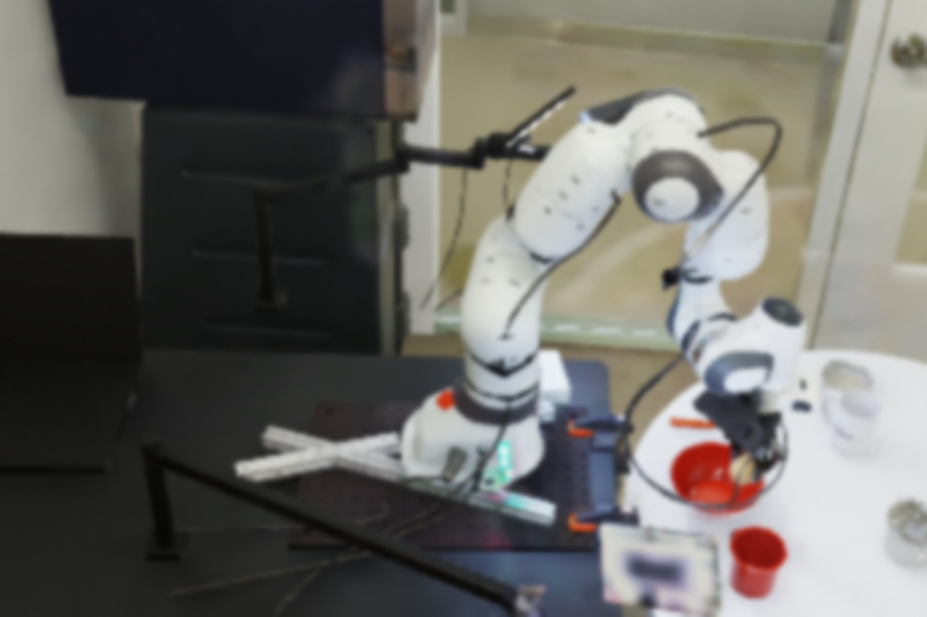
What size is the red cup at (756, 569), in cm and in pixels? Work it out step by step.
Actual size ~ 11.3 cm
Endpoints: (754, 600), (760, 528)
Size in the image = sqrt((760 - 754)**2 + (600 - 528)**2) = 72 px
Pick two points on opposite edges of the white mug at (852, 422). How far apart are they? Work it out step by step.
Actual size ~ 12.2 cm
Endpoints: (852, 390), (852, 458)
Size in the image = 458 - 390 = 68 px
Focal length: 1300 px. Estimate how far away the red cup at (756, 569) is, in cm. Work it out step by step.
Depth = focal length * actual size / size in the image = 1300 * 11.3 / 72 = 204.0 cm
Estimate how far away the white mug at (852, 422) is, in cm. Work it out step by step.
Depth = focal length * actual size / size in the image = 1300 * 12.2 / 68 = 233.2 cm
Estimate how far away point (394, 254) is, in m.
3.257
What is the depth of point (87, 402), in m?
2.117
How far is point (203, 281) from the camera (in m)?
3.004
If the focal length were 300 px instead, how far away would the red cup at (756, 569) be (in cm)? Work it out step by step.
Depth = focal length * actual size / size in the image = 300 * 11.3 / 72 = 47.1 cm
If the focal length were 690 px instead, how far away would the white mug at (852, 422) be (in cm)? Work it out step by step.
Depth = focal length * actual size / size in the image = 690 * 12.2 / 68 = 123.8 cm
